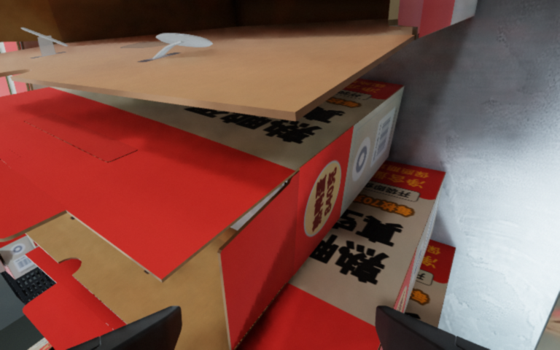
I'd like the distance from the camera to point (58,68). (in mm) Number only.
122
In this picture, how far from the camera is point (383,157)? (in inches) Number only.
13.3
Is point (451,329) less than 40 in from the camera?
yes
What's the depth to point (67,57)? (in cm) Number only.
15.3
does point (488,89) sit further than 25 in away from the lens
no
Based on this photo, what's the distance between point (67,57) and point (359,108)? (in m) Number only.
0.200
